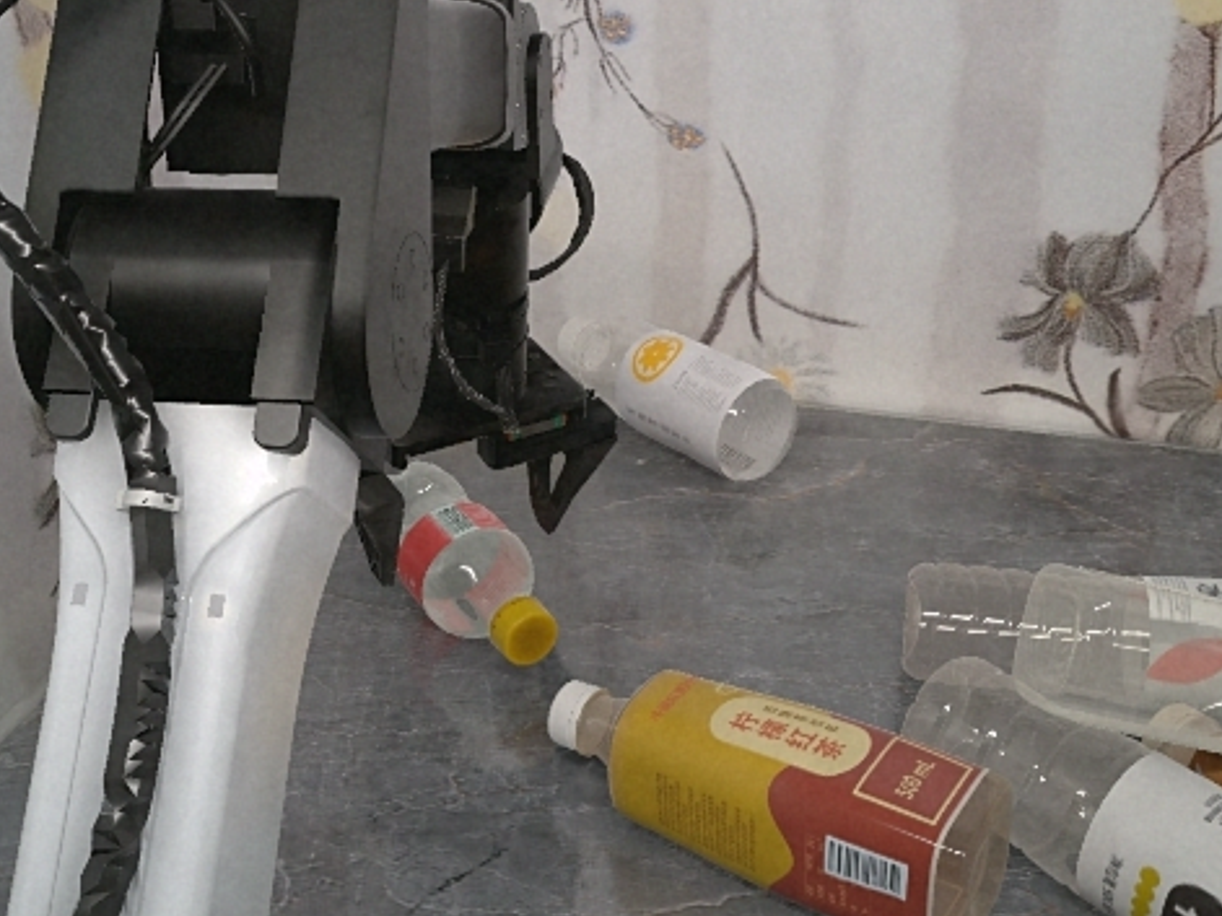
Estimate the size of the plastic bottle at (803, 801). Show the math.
True span ≈ 18.4 cm
Edge pixels: (581, 712), (1003, 881)
Apparent span = sqrt((1003 - 581)^2 + (881 - 712)^2) = 455 px
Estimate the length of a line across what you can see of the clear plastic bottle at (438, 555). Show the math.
True span ≈ 5.8 cm
Edge pixels: (407, 587), (486, 508)
Apparent span = sqrt((486 - 407)^2 + (587 - 508)^2) = 112 px
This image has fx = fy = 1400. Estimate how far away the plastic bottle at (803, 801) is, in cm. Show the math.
Distance = focal length * true span / apparent span = 1400 * 18.4 / 455 = 56.6 cm
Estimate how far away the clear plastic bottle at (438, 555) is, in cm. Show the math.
Distance = focal length * true span / apparent span = 1400 * 5.8 / 112 = 72.5 cm
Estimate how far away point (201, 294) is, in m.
0.33
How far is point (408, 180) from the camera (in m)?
0.36
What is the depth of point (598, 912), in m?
0.57
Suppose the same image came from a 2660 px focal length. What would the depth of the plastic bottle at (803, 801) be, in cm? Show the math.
Distance = focal length * true span / apparent span = 2660 * 18.4 / 455 = 107.6 cm
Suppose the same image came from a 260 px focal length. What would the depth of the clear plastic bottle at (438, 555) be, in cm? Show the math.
Distance = focal length * true span / apparent span = 260 * 5.8 / 112 = 13.5 cm
